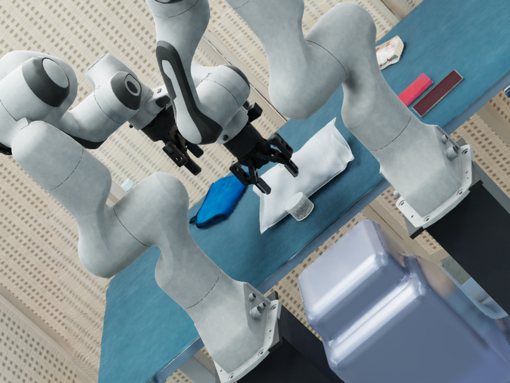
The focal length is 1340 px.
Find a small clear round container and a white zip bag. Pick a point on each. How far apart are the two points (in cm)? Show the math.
Small clear round container: pixel (306, 208), depth ≈ 295.7 cm
White zip bag: pixel (334, 154), depth ≈ 298.3 cm
Difference across the image ≈ 13.4 cm
Depth difference = 298.3 - 295.7 = 2.6 cm
Total distance = √(difference across the image² + depth difference²) = √(13.4² + 2.6²) = 13.6 cm
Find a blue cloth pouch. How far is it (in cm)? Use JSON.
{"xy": [224, 197], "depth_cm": 338.7}
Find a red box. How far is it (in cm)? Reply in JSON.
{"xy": [423, 79], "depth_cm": 300.8}
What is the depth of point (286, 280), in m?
3.786
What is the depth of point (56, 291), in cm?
373.0
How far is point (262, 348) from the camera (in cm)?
263.0
